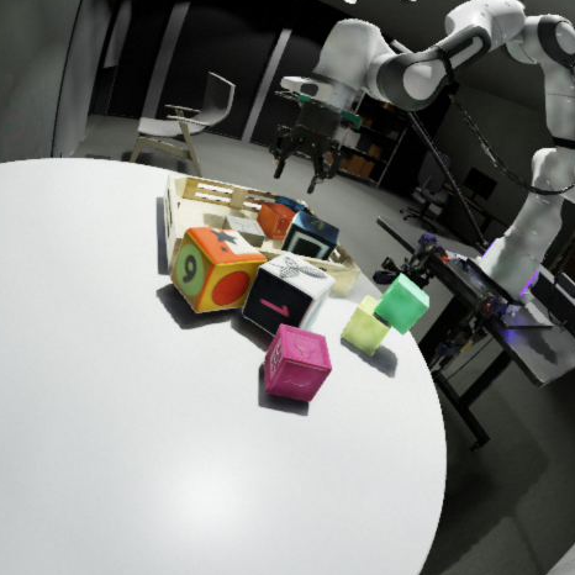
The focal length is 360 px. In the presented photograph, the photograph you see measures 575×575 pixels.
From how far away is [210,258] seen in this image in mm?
393

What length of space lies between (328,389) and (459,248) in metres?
0.949

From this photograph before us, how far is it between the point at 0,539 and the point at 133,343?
0.235 m

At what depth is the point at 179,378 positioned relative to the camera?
1.115 ft

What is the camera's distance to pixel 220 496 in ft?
0.827

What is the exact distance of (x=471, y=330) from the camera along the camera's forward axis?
682 mm

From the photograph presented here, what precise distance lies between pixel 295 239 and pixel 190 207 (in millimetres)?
235

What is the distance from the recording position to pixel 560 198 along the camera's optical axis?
731 millimetres

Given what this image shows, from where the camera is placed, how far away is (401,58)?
489 mm

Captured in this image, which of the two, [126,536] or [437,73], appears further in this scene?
[437,73]

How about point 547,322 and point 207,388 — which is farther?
point 547,322

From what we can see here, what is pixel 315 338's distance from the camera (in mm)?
393

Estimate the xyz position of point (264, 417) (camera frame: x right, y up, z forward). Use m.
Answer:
(-0.022, -0.127, 0.340)

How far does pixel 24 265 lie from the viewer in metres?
0.381

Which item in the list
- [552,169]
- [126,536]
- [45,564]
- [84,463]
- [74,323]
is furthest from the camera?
[552,169]

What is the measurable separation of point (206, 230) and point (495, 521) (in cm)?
168.0

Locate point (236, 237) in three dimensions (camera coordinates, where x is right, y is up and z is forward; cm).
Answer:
(-6.3, 6.3, 45.3)

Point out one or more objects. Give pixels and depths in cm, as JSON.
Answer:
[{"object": "magenta block", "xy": [306, 369], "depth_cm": 35.7}, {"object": "green block", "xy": [404, 316], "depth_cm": 47.4}]
